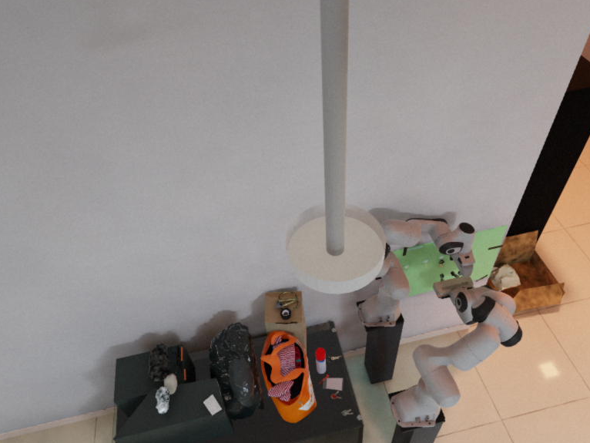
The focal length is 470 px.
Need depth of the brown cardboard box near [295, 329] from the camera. About 7.6ft.
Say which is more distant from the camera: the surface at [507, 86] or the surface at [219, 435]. The surface at [219, 435] is the more distant one.
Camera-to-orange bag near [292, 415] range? Its depth is about 7.5ft.
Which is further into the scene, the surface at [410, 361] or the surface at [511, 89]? The surface at [410, 361], by depth.
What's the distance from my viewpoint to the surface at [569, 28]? 5.2ft, roughly.
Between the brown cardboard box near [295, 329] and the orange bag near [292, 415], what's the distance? Just about 1.3ft.
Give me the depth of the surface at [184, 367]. 7.5ft.
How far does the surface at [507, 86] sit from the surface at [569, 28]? Approximately 0.9ft.
